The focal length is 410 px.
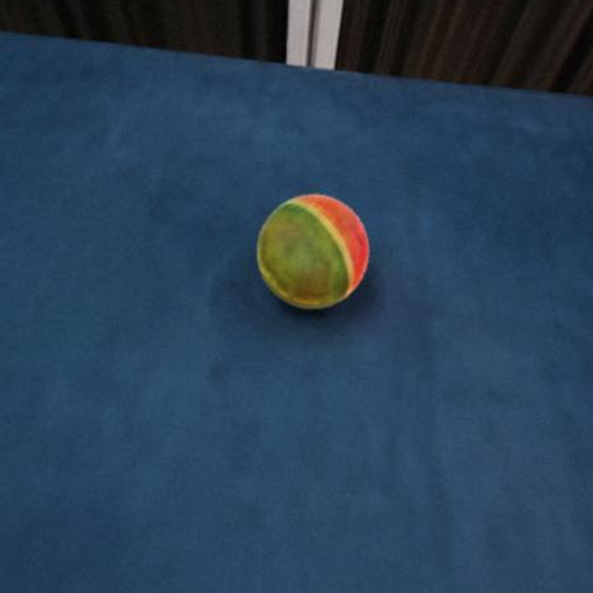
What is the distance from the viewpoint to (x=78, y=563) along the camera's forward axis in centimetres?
12.4

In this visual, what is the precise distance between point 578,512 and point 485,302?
0.094 m

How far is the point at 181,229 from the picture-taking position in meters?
0.216

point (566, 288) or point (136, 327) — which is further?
point (566, 288)

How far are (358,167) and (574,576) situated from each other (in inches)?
8.60

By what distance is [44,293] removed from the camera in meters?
0.186

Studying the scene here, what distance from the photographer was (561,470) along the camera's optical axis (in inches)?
6.06

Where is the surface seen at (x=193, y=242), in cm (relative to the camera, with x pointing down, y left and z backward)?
(-2.7, 5.3, -21.1)

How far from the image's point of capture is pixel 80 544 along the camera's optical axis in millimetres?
128

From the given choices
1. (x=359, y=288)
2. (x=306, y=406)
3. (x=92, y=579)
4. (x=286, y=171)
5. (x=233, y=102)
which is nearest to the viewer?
(x=92, y=579)

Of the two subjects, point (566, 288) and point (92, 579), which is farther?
point (566, 288)

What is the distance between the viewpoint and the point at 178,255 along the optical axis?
0.205 metres

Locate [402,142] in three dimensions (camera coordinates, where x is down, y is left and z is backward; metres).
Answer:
(-0.095, -0.066, -0.272)

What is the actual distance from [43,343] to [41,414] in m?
0.033

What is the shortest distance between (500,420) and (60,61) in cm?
35.7

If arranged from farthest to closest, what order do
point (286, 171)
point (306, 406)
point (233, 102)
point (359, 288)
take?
point (233, 102)
point (286, 171)
point (359, 288)
point (306, 406)

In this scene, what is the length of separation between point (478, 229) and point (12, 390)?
9.30 inches

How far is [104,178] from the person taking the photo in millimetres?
235

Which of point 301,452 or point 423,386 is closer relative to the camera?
point 301,452

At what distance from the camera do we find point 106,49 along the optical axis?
1.036 ft

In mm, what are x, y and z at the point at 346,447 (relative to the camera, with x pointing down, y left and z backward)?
(59, -19, -154)

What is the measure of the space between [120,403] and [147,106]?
20.5 cm

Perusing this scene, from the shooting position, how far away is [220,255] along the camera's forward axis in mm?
207
